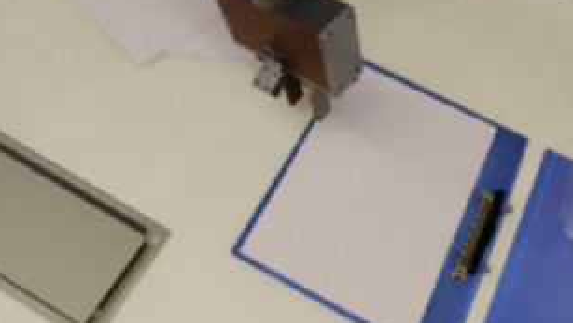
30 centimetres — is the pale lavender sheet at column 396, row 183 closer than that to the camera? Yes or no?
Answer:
no
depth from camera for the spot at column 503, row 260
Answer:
The distance between the lens and the spot at column 503, row 260 is 57.0 centimetres.
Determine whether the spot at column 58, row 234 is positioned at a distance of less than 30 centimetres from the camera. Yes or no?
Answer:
no
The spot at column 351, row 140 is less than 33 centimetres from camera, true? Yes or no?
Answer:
no
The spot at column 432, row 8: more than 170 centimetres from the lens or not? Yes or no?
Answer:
no
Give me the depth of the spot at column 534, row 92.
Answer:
Measured from the camera, the spot at column 534, row 92 is 66.5 centimetres away.
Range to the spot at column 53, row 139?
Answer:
The spot at column 53, row 139 sits 62.1 centimetres from the camera.
